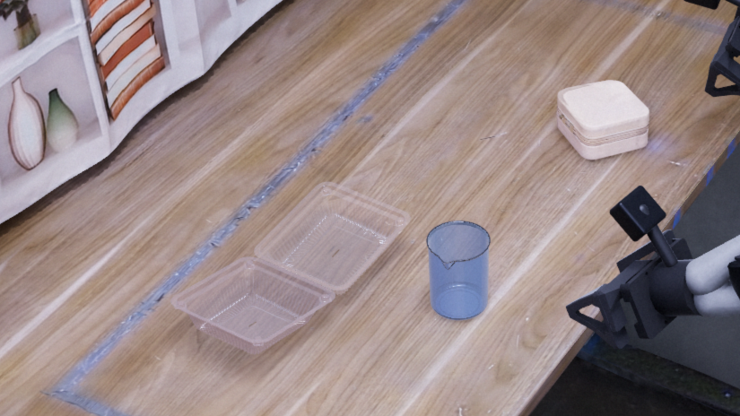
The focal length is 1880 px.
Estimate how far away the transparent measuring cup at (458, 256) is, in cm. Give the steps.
True span ≈ 11.4 cm
Opposite edges: (458, 220), (458, 319)
Span in the image = 319 − 220 = 99 px
Distance from the camera = focal length × true span / span in the image = 1880 × 11.4 / 99 = 216.5 cm
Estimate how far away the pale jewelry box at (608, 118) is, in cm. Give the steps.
True span ≈ 12.5 cm
Opposite edges: (558, 127), (649, 111)
Span in the image = √((649 − 558)² + (127 − 111)²) = 92 px
Distance from the camera = focal length × true span / span in the image = 1880 × 12.5 / 92 = 255.4 cm
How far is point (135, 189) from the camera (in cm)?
237.7
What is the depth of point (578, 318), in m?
1.952
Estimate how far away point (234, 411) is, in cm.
205.8
